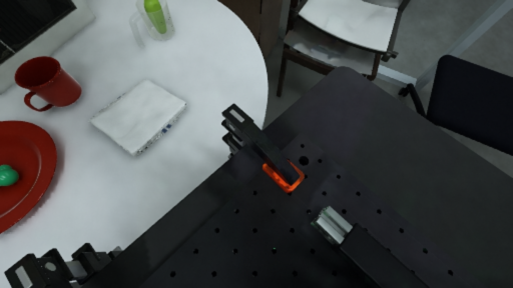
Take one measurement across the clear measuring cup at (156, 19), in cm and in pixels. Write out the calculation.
Physical size: about 10.8 cm
Edges: (131, 27), (171, 15)
Apparent size = sqrt((171 - 131)^2 + (27 - 15)^2) = 42 px
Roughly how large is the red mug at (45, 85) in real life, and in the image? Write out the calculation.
Physical size: about 10.5 cm
Edges: (26, 104), (63, 69)
Apparent size = sqrt((63 - 26)^2 + (104 - 69)^2) = 51 px
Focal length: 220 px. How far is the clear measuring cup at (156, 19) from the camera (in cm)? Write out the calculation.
Depth = focal length * physical size / apparent size = 220 * 10.8 / 42 = 56.6 cm
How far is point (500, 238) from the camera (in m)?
0.229
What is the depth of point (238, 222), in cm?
21.5
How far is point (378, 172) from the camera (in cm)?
25.5
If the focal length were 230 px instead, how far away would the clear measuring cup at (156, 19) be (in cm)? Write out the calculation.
Depth = focal length * physical size / apparent size = 230 * 10.8 / 42 = 59.1 cm
